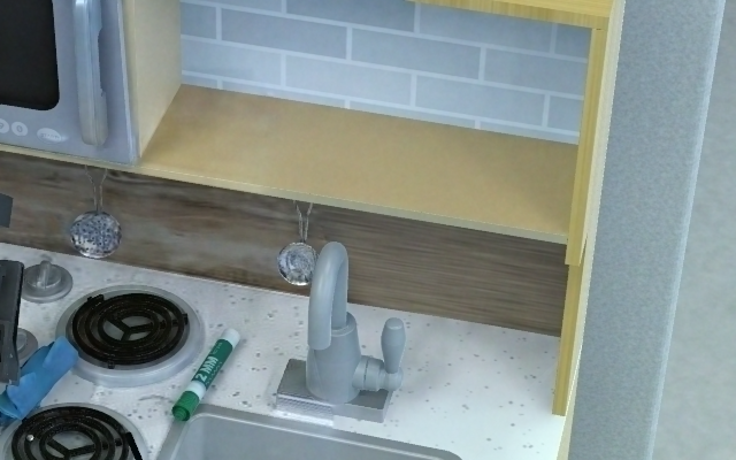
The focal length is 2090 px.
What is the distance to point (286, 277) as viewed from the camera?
6.240 ft

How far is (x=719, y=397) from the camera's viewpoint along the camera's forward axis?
9.100 ft

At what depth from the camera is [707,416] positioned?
9.000ft

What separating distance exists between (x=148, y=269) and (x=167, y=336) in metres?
0.12

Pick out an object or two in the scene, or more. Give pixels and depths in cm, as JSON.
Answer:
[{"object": "silver slotted ladle", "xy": [101, 248], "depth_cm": 193.7}, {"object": "blue cloth", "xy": [50, 370], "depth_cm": 183.9}, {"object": "green marker", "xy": [202, 383], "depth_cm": 184.8}, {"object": "tap spout", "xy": [329, 276], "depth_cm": 170.5}, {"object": "stove knob", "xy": [40, 278], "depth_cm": 195.4}, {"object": "tap lever", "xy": [390, 336], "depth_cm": 179.2}]

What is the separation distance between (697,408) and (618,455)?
2.136 feet

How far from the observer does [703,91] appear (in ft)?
6.04

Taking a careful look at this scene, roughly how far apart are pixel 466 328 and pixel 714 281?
1.09 meters

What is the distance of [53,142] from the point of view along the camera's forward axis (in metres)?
1.73

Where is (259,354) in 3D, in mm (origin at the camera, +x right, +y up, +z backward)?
(-99, -114, -1907)

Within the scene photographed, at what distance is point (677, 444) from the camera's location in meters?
2.70

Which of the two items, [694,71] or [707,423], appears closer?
[694,71]

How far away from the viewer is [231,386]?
187.2cm

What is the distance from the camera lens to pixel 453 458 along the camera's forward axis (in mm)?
1805

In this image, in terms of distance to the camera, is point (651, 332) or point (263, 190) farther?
point (651, 332)

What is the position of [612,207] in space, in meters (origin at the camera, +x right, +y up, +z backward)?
(0.227, 0.021, -1.941)

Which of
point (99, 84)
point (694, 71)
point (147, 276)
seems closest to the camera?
point (99, 84)

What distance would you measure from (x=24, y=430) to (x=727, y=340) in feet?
4.35
